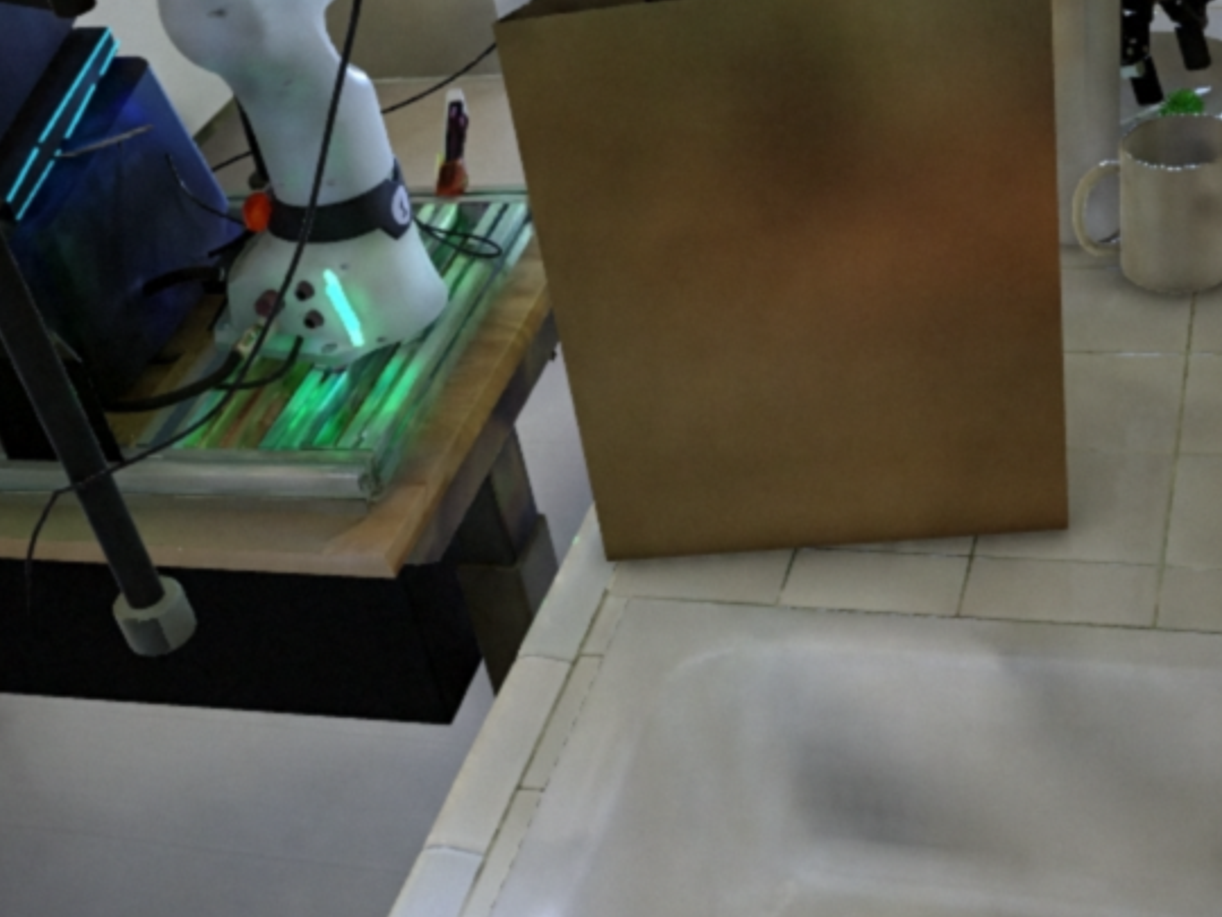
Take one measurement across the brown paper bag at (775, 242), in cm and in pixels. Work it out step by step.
Actual span ~ 28.5 cm
Edges: (540, 250), (1058, 233)
Apparent span = sqrt((1058 - 540)**2 + (250 - 233)**2) = 518 px
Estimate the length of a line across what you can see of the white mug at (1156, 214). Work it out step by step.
Actual span ~ 12.3 cm
Edges: (1153, 289), (1161, 115)
Apparent span = sqrt((1161 - 1153)**2 + (289 - 115)**2) = 174 px
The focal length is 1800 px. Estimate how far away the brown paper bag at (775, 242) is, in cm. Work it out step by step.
Depth = focal length * actual span / apparent span = 1800 * 28.5 / 518 = 99.0 cm
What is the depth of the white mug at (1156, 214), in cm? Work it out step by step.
Depth = focal length * actual span / apparent span = 1800 * 12.3 / 174 = 127.2 cm
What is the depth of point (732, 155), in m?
0.961
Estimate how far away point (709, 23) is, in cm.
91.2
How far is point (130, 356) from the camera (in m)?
1.750
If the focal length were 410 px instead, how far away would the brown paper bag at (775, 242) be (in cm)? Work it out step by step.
Depth = focal length * actual span / apparent span = 410 * 28.5 / 518 = 22.6 cm
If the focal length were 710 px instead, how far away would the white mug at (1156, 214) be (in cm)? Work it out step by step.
Depth = focal length * actual span / apparent span = 710 * 12.3 / 174 = 50.2 cm
